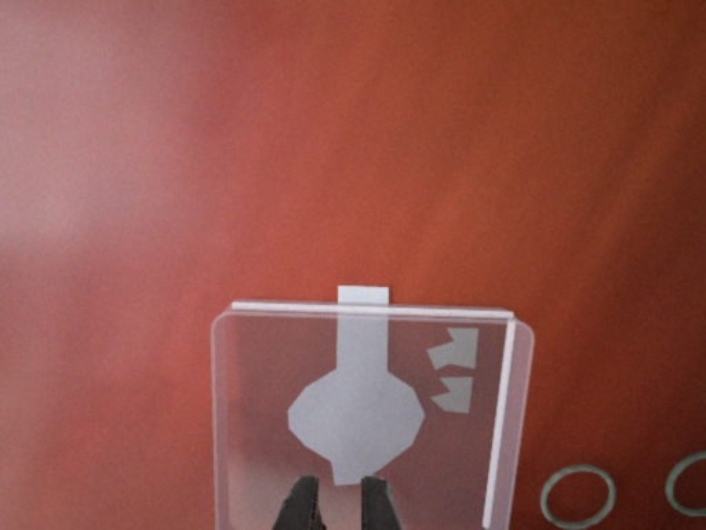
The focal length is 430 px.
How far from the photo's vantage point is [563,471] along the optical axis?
4.50 inches

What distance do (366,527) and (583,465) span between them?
0.070 meters

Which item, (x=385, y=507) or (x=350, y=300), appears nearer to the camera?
(x=385, y=507)

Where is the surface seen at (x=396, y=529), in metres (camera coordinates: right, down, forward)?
(0.008, 0.046, 0.076)

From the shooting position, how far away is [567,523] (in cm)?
11.9

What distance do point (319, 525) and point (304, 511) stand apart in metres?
0.015

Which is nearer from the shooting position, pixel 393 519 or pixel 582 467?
pixel 393 519

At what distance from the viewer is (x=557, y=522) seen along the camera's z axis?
118 mm

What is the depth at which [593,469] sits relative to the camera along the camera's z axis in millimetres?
114

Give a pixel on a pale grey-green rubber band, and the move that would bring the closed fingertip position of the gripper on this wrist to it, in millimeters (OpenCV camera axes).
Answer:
(577,467), offset (62, 3, 20)

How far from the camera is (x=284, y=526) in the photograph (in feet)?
0.249

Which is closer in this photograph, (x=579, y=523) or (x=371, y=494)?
(x=371, y=494)

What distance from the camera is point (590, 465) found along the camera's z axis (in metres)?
0.114

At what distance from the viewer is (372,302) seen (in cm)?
10.2

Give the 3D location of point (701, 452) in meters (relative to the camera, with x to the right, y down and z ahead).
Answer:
(0.092, 0.050, 0.115)

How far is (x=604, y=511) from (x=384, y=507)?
7.6 cm

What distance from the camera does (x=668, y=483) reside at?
4.58 inches
